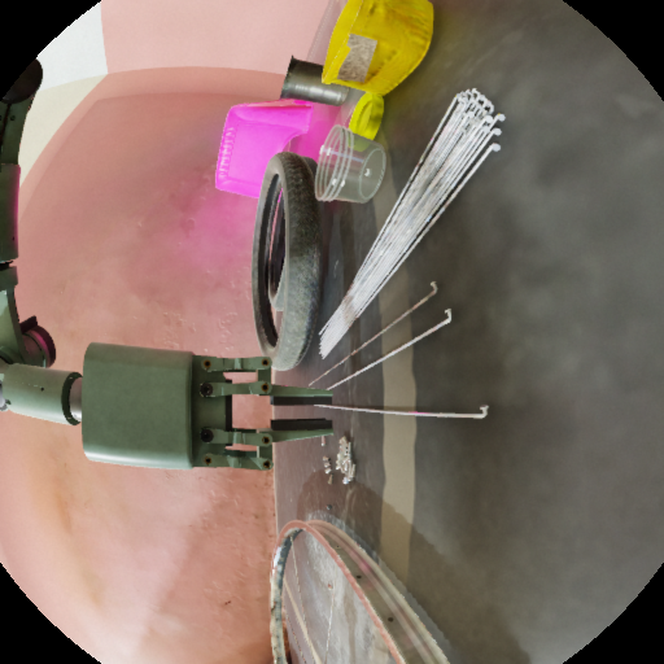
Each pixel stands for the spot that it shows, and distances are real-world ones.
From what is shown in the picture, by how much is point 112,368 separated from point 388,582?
0.266 metres

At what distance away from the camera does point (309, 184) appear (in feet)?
1.133

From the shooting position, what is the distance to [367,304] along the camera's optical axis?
9.47 inches

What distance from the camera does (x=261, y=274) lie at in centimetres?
72.5

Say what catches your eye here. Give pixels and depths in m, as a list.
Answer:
- yellow plastic container (380,39): 0.129 m
- silver spoke (480,161): 0.114 m
- spoked bicycle wheel (359,573): 0.170 m
- clear plastic cup (354,160): 0.203 m
- large black tyre (300,196): 0.335 m

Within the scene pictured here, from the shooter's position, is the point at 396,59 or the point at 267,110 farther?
the point at 267,110

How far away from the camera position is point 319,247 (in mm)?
348

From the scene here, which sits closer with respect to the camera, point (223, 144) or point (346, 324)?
point (346, 324)

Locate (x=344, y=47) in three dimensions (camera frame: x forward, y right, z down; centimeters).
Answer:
(13.7, 1.0, -22.5)

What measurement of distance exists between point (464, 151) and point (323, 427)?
0.727 feet

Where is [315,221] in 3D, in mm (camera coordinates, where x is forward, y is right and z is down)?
(340, -21, -143)

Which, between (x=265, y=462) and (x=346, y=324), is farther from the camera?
(x=346, y=324)

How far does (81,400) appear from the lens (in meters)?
0.150

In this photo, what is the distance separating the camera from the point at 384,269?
210mm

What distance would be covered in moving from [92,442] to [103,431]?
1.5 centimetres

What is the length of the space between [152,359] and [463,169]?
24.3cm

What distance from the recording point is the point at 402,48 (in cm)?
13.6

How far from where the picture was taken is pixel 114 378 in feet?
0.534
